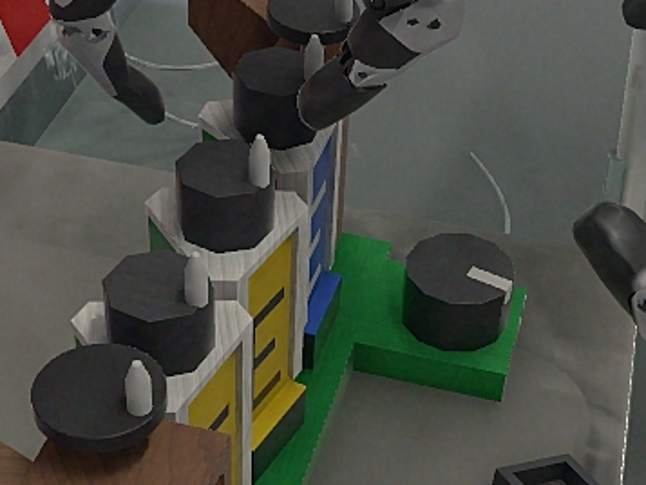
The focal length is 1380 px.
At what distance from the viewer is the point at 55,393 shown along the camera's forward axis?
347 millimetres

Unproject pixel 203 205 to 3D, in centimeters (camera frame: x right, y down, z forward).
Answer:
(-3.5, -1.1, 41.5)

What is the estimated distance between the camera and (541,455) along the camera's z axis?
20.27 inches

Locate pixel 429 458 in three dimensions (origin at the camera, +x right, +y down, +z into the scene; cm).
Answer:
(4.0, 8.1, 51.2)

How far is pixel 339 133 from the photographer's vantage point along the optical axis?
0.494 metres

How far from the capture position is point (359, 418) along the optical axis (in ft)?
1.727

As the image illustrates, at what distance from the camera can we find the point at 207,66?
2.050 metres

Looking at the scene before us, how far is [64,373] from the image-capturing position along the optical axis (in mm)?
352

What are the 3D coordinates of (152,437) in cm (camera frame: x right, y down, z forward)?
(-4.4, 5.1, 36.1)

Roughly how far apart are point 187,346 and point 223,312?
2.8 cm

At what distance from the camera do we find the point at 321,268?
52.8 cm

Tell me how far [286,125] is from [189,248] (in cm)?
6.1

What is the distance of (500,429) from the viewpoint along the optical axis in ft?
1.720

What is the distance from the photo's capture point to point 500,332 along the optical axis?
537 mm
